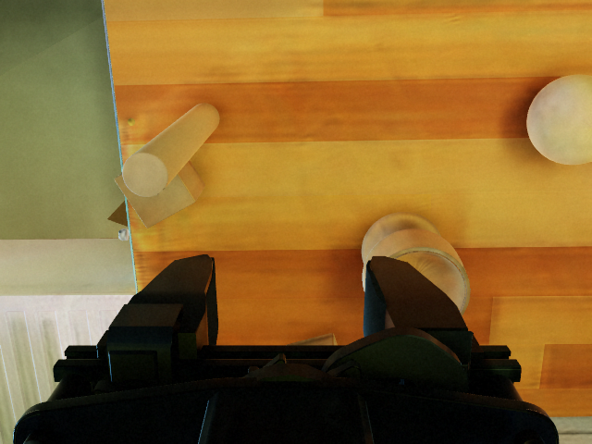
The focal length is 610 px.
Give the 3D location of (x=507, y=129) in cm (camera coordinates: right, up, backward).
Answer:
(10.7, 4.7, -30.8)

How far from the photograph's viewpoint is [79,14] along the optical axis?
1.258ft

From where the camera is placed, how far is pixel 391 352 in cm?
11.8

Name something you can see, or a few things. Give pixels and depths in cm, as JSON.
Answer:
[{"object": "wooden cylindrical stick", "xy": [154, 169], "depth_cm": 19.9}]

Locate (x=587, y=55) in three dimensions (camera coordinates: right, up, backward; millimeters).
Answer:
(142, 81, -295)

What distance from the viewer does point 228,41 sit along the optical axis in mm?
298

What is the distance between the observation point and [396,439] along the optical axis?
0.113m

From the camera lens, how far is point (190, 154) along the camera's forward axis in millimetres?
236

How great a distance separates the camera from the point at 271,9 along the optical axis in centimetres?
29.3

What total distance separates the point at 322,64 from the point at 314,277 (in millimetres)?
115

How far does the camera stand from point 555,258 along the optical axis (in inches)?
12.99

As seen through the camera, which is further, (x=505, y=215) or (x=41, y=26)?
(x=41, y=26)

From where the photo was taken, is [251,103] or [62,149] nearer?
[251,103]

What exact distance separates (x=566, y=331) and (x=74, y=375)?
296 millimetres

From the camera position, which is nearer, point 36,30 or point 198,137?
point 198,137

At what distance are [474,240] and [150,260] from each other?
0.584ft

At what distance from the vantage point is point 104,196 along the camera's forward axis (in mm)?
422

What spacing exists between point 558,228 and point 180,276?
23.9 centimetres
